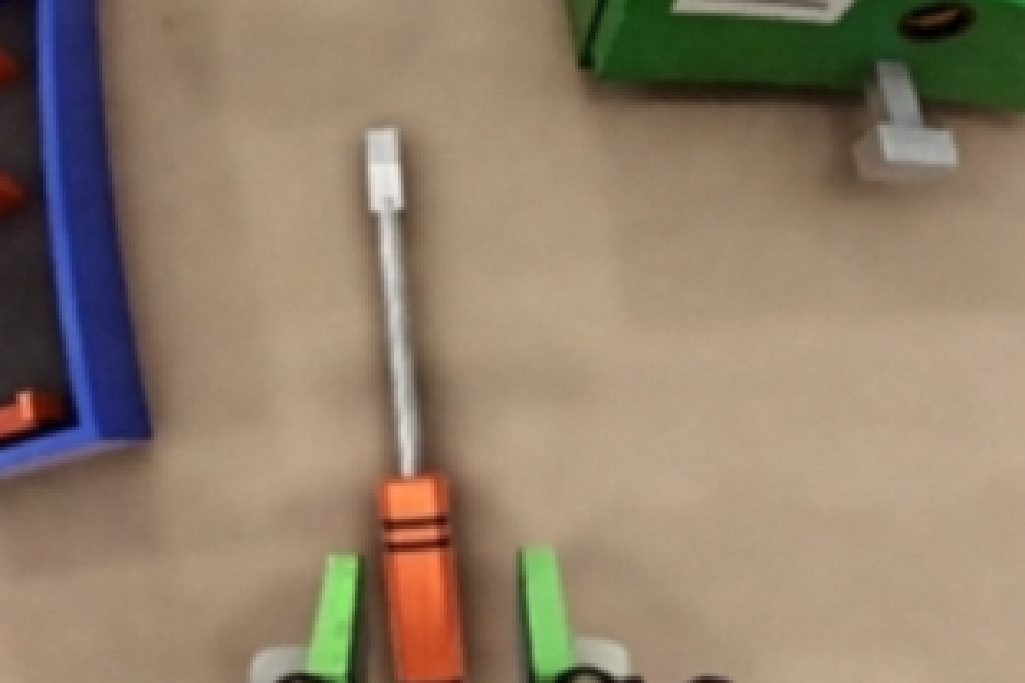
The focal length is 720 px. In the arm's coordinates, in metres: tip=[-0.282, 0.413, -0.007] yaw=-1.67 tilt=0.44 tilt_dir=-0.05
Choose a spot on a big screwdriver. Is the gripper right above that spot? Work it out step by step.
Big screwdriver: at (425, 651)
Spot straight below the gripper: (446, 561)
Offset right in the picture ≈ -0.007 m
Offset up in the picture ≈ -0.025 m
Picture right, in the arm's axes = (cos(yaw), sin(yaw)) = (cos(-1.67), sin(-1.67)) = (-0.099, -0.995)
Picture up, in the arm's axes = (-sin(yaw), cos(yaw)) = (0.995, -0.099)
Move = offset right * picture right + offset up * picture up = -0.007 * (-0.099, -0.995) + (-0.025) * (0.995, -0.099) = (-0.024, 0.009) m
Target = tip + move = (-0.282, 0.413) + (-0.024, 0.009) = (-0.306, 0.422) m
Length of the move = sqrt((-0.024)^2 + 0.009^2) = 0.026 m
Lined up (within 0.02 m)? 0.026 >= 0.02, so no
